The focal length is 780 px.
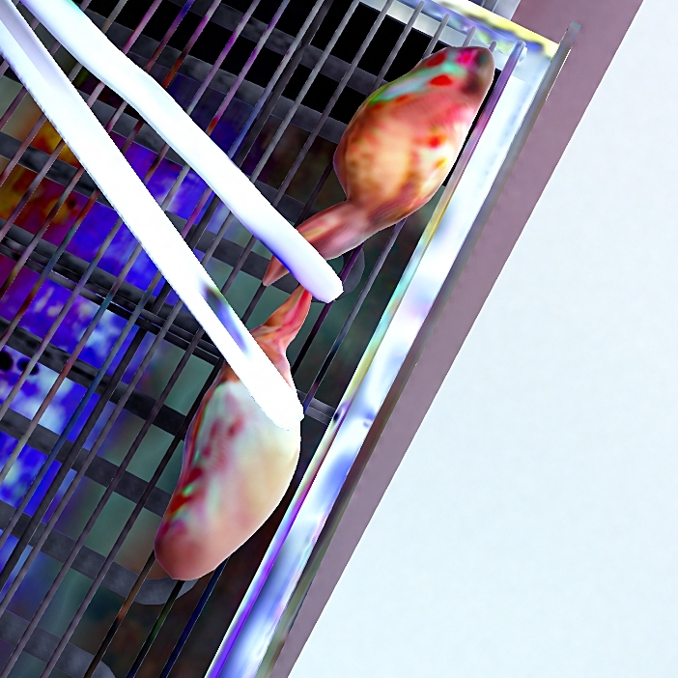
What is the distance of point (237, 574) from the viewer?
0.543m

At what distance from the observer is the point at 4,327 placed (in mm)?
414

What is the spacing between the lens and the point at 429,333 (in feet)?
1.291

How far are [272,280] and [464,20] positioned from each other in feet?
0.628

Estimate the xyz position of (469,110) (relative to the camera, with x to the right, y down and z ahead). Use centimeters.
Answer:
(6.7, -11.6, 39.6)

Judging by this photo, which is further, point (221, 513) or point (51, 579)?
point (51, 579)

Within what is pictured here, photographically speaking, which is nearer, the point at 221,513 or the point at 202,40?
the point at 221,513

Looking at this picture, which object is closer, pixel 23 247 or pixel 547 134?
pixel 23 247

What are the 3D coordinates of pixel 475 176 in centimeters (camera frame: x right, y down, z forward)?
(7.6, -9.1, 43.4)

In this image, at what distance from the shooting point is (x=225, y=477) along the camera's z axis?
34.4cm

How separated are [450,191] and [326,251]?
0.256 feet

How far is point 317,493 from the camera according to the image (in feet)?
1.291

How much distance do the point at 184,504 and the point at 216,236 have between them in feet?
0.471

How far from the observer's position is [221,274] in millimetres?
587

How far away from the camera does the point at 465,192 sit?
43.1 centimetres

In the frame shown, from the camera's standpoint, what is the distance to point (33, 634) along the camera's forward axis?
0.382m

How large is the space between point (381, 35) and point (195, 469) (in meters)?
0.287
